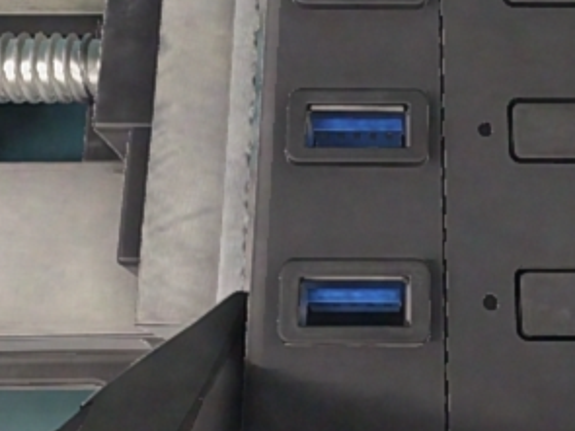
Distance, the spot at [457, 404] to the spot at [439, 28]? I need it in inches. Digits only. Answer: 2
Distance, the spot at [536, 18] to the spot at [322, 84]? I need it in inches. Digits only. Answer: 1
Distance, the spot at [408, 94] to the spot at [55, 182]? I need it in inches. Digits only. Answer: 4
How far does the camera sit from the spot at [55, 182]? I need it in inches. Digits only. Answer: 7
